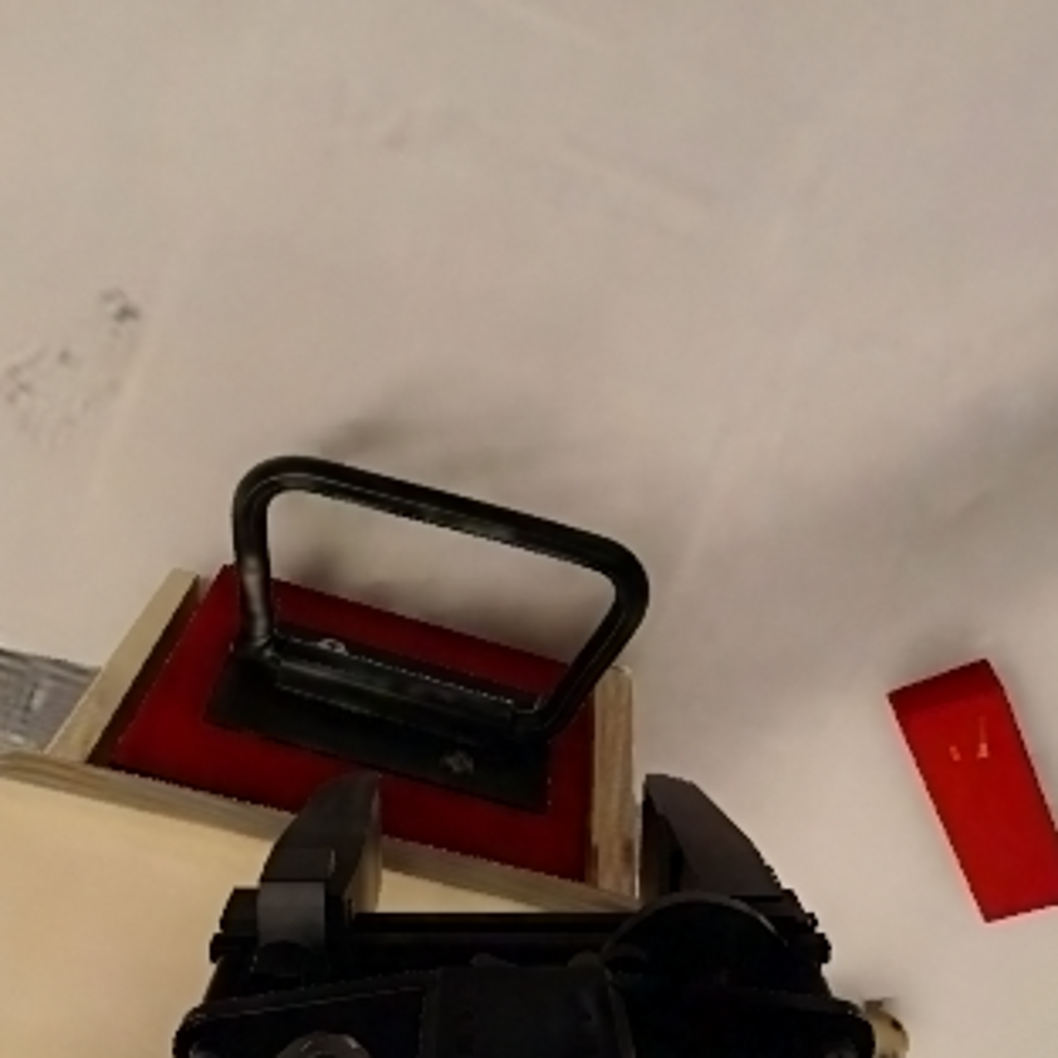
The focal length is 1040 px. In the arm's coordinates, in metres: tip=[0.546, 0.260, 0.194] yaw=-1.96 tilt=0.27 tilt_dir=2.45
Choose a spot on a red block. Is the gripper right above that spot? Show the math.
Red block: at (992, 792)
Where the gripper would land: (532, 579)
Error right in the picture ≈ 0.137 m
Error up in the picture ≈ -0.056 m
Picture right, in the arm's axes = (cos(yaw), sin(yaw)) = (cos(-1.96), sin(-1.96)) = (-0.379, -0.925)
Picture up, in the arm's axes = (-sin(yaw), cos(yaw)) = (0.925, -0.379)
Move = error right × picture right + error up × picture up = 0.137 × (-0.379, -0.925) + (-0.056) × (0.925, -0.379) = (-0.104, -0.106) m
Target = tip + move = (0.546, 0.260) + (-0.104, -0.106) = (0.442, 0.154) m
Distance to move = √((-0.104)² + (-0.106)²) = 0.148 m
Lined up (within 0.02 m)? 0.148 ≥ 0.02, so no
